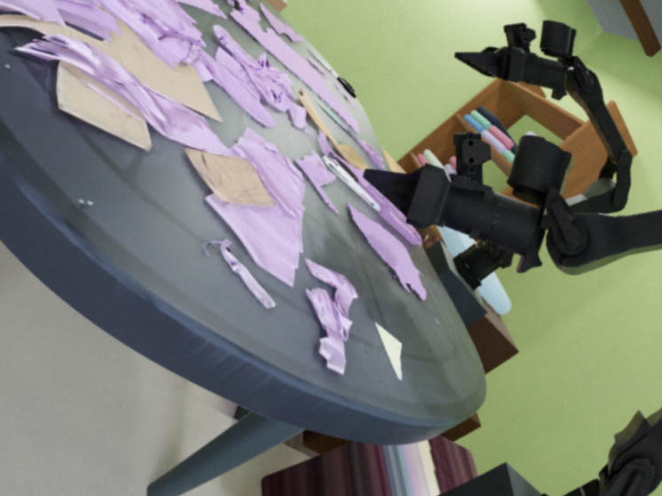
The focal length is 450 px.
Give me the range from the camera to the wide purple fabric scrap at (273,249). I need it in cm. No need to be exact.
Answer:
32 cm.
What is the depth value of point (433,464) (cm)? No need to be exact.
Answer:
85 cm.
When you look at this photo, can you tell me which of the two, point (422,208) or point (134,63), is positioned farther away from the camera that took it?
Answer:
Point (422,208).
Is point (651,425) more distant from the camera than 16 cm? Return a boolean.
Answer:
True
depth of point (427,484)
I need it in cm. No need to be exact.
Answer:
79 cm.
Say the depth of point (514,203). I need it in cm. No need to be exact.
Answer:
46 cm.
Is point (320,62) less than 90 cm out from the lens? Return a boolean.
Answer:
False
